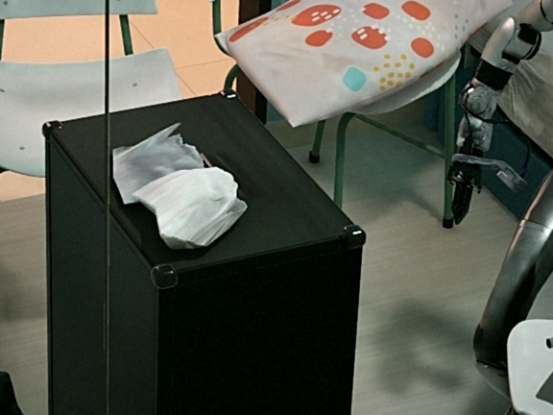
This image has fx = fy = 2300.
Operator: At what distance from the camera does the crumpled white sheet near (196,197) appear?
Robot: About 333cm.
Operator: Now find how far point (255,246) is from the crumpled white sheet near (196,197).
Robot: About 11cm.
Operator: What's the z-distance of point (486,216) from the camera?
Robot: About 510cm.
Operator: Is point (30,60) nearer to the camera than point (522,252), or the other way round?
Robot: Point (522,252).
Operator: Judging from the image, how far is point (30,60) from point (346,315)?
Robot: About 239cm.
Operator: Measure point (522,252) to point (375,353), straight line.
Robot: About 59cm.
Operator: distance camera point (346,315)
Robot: About 344cm.
